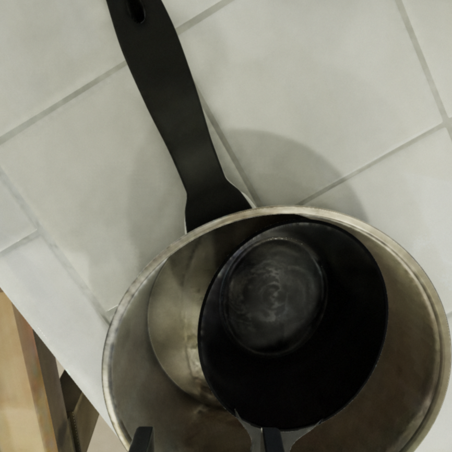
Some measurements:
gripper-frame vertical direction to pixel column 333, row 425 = down
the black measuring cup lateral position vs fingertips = right by 1.6in
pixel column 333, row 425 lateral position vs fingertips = right by 2.8in
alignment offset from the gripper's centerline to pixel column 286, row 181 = right by 1.6in, up by 4.2in
